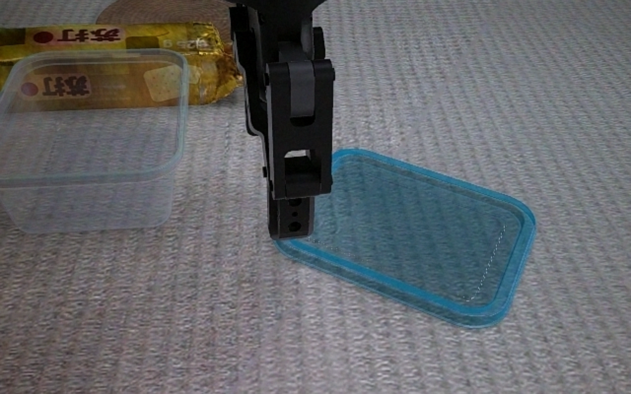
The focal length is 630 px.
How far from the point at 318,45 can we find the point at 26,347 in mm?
205

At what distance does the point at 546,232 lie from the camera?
0.388 m

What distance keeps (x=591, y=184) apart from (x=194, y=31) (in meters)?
0.310

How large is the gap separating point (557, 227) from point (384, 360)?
15.5 centimetres

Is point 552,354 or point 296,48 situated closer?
point 296,48

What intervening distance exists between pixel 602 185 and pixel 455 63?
0.595 ft

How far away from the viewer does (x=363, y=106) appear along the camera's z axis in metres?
0.491

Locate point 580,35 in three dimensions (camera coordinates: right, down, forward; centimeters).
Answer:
(25.5, -15.5, 60.3)

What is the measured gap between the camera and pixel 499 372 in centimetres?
30.9

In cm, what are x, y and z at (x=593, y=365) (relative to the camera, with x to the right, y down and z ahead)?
(13.9, 8.5, 31.4)

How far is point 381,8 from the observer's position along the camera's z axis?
634mm

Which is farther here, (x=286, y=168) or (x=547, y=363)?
(x=547, y=363)

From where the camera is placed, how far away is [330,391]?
0.297 metres

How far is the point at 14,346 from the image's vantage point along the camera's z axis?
0.310 meters

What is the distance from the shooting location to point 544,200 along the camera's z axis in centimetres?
41.2

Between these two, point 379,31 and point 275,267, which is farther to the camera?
point 379,31

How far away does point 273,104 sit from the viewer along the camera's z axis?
23.6cm
